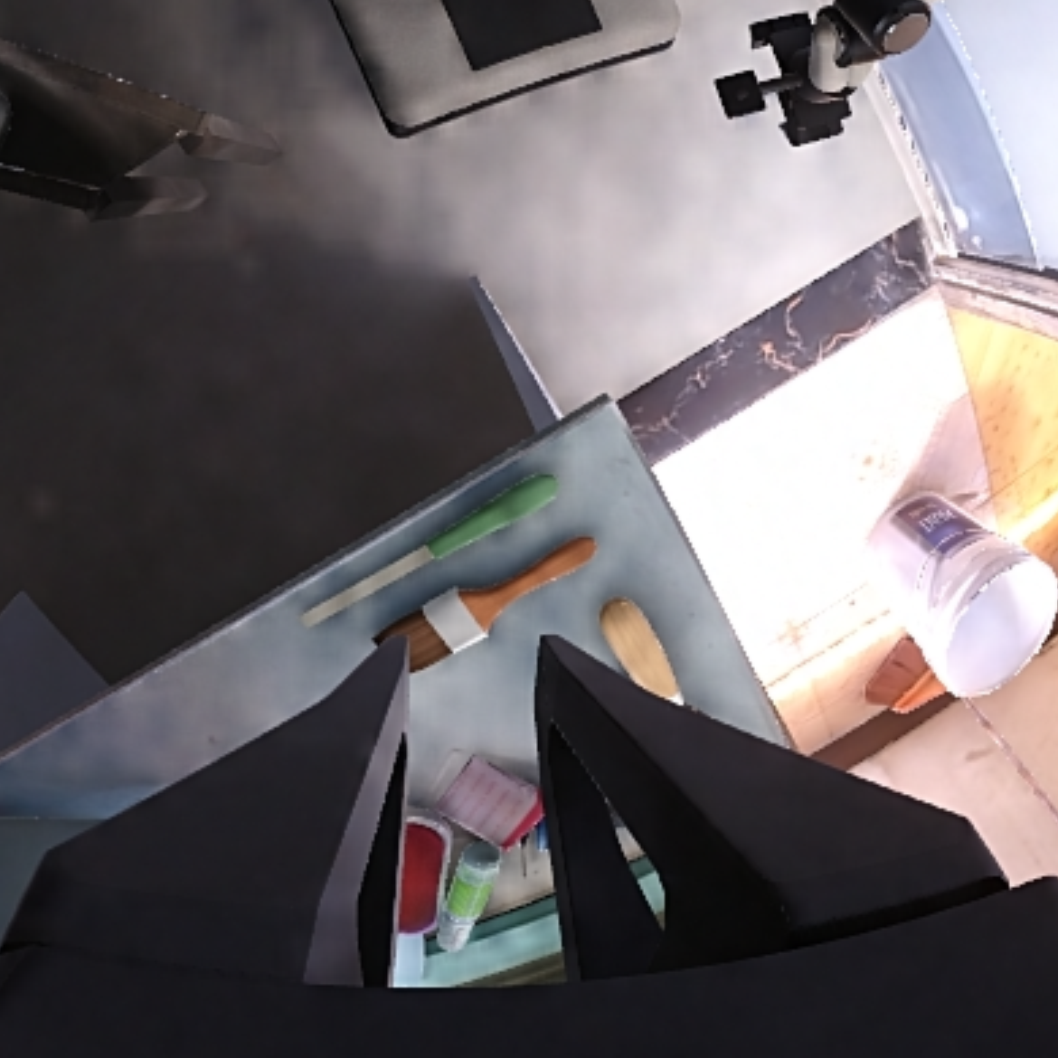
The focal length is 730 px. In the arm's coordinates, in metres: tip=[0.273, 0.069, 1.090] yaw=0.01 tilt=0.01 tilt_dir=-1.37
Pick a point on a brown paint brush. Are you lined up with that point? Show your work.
Brown paint brush: pixel (448, 636)
Going straight down, the gripper lands at: (431, 235)
Gap right in the image ≈ 0.005 m
Gap up in the image ≈ -0.168 m
Image right, in the arm's axes = (cos(yaw), sin(yaw)) = (cos(0.01), sin(0.01)) = (1.000, 0.010)
Image up, in the arm's axes = (-sin(yaw), cos(yaw)) = (-0.010, 1.000)
Move = gap right · image right + gap up · image up = 0.005 · (1.000, 0.010) + (-0.168) · (-0.010, 1.000) = (0.007, -0.168) m
New position = tip + move = (0.273, 0.069) + (0.007, -0.168) = (0.280, -0.099) m
Distance to move = √(0.007² + (-0.168)²) = 0.168 m
Lined up (within 0.02 m)? 0.168 ≥ 0.02, so no
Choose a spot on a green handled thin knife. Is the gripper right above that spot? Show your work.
Green handled thin knife: pixel (541, 489)
Going straight down, the gripper lands at: (431, 235)
Gap right in the image ≈ 0.052 m
Gap up in the image ≈ -0.078 m
Image right, in the arm's axes = (cos(yaw), sin(yaw)) = (cos(0.01), sin(0.01)) = (1.000, 0.010)
Image up, in the arm's axes = (-sin(yaw), cos(yaw)) = (-0.010, 1.000)
Move = gap right · image right + gap up · image up = 0.052 · (1.000, 0.010) + (-0.078) · (-0.010, 1.000) = (0.053, -0.077) m
New position = tip + move = (0.273, 0.069) + (0.053, -0.077) = (0.326, -0.008) m
Distance to move = √(0.053² + (-0.077)²) = 0.093 m
Lined up (within 0.02 m)? 0.093 ≥ 0.02, so no
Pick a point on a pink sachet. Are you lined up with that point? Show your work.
Pink sachet: pixel (503, 820)
Going straight down, the gripper lands at: (431, 235)
Gap right in the image ≈ 0.045 m
Gap up in the image ≈ -0.326 m
Image right, in the arm's axes = (cos(yaw), sin(yaw)) = (cos(0.01), sin(0.01)) = (1.000, 0.010)
Image up, in the arm's axes = (-sin(yaw), cos(yaw)) = (-0.010, 1.000)
Move = gap right · image right + gap up · image up = 0.045 · (1.000, 0.010) + (-0.326) · (-0.010, 1.000) = (0.048, -0.326) m
New position = tip + move = (0.273, 0.069) + (0.048, -0.326) = (0.321, -0.257) m
Distance to move = √(0.048² + (-0.326)²) = 0.330 m
Lined up (within 0.02 m)? 0.330 ≥ 0.02, so no
